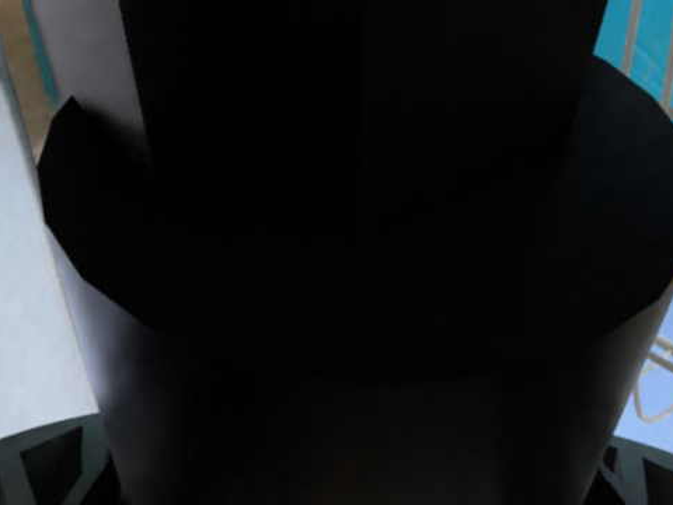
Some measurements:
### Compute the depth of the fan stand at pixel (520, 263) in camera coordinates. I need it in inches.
Roughly 1.6 in.

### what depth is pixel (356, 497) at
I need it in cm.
About 4.0 cm.

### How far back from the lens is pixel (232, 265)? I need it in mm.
The camera is 39 mm from pixel (232, 265).

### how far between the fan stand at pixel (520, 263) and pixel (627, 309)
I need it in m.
Close to 0.006 m.

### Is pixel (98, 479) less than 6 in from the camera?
yes

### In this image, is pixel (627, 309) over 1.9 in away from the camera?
no

